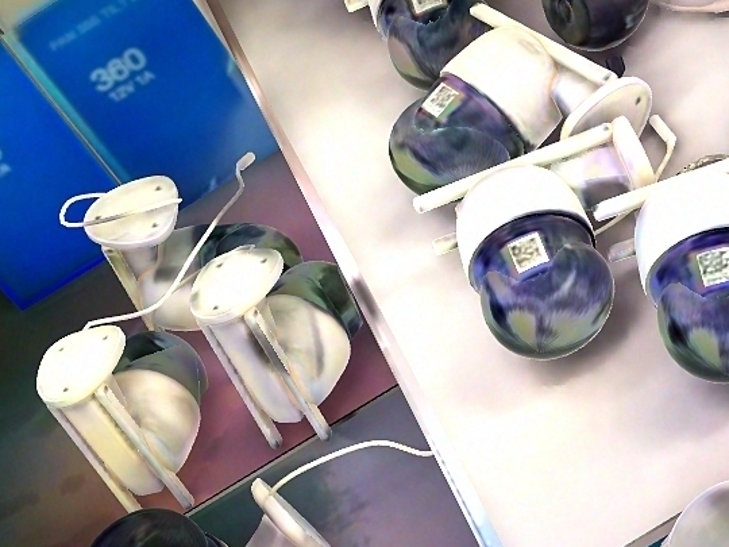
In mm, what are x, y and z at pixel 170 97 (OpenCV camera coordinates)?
(-170, -154, 1490)

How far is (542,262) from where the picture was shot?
1048 millimetres

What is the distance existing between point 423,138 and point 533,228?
0.14 m

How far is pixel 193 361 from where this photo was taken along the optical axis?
136.7 centimetres

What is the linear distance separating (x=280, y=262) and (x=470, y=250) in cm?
21.2

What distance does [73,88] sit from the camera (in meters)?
1.45

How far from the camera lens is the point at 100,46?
4.710ft

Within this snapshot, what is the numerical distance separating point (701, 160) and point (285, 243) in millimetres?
389

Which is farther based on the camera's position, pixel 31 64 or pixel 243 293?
pixel 31 64

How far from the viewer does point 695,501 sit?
926 millimetres

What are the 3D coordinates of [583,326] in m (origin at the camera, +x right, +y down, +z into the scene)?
(0.136, 0.033, 1.049)

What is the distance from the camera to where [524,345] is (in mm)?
1052

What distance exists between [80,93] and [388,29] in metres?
0.31

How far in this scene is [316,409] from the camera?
1.30 meters

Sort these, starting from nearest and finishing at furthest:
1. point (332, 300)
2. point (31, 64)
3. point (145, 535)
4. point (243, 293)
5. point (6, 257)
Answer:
point (145, 535) < point (243, 293) < point (332, 300) < point (31, 64) < point (6, 257)

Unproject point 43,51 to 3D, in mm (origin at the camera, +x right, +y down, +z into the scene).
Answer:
(-268, -185, 1421)

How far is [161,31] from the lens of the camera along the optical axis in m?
1.45

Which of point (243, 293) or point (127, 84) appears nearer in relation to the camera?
point (243, 293)

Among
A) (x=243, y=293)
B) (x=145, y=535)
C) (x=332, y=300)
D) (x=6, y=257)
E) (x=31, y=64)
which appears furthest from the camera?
(x=6, y=257)

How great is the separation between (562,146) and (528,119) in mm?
60

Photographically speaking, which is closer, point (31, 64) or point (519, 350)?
point (519, 350)

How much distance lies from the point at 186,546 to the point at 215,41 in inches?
19.63

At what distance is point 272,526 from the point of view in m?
1.22
